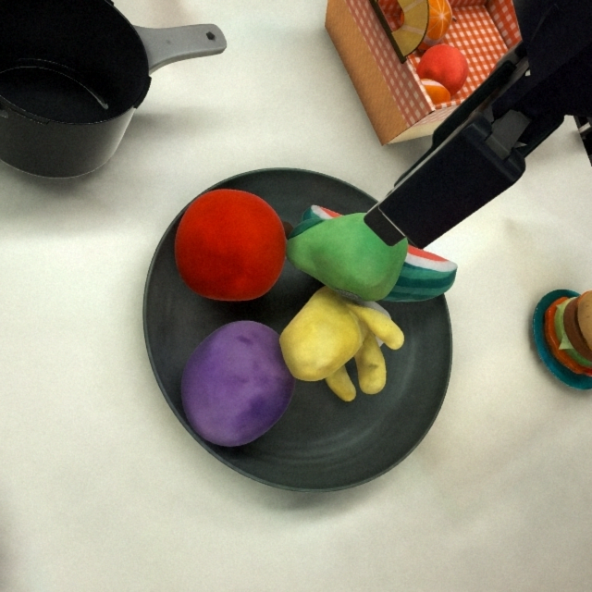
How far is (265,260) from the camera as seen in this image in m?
0.406

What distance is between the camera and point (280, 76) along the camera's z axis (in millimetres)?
555

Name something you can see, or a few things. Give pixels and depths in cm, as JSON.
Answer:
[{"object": "burger tomato", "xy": [561, 353], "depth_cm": 55.4}, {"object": "purple plush toy", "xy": [242, 357], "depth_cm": 38.9}, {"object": "yellow plush toy", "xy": [307, 339], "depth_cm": 38.5}, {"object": "red plush tomato", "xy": [245, 260], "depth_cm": 39.9}, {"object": "burger patty", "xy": [573, 329], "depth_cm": 54.3}]

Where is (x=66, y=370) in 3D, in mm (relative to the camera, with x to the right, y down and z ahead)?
(-157, 51, 412)

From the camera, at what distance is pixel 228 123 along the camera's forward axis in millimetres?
519

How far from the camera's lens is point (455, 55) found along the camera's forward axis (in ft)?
1.878

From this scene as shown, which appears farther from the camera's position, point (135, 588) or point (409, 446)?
point (409, 446)

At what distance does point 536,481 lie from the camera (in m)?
0.530

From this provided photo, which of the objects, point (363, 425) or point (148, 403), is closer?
point (148, 403)

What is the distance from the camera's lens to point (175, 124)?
1.639 ft

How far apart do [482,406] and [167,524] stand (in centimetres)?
28.5

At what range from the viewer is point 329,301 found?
426mm

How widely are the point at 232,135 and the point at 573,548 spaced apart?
1.515 ft

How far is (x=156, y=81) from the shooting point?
1.656 ft

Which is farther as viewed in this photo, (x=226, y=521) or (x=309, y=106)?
(x=309, y=106)

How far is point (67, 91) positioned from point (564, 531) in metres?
0.551

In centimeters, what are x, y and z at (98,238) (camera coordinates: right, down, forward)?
(-14.6, -4.3, 44.7)

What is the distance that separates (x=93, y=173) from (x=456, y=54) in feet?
1.162
